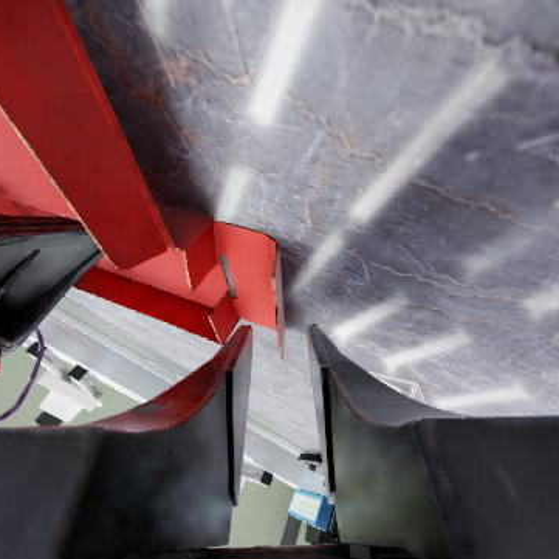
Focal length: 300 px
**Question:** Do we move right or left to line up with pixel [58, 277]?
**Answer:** left

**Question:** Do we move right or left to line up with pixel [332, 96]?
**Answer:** right

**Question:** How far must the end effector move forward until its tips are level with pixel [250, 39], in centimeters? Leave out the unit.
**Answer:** 2.4

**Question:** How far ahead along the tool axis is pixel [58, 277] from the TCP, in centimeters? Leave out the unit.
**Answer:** 3.9

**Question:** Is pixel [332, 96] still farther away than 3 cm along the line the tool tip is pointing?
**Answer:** nope

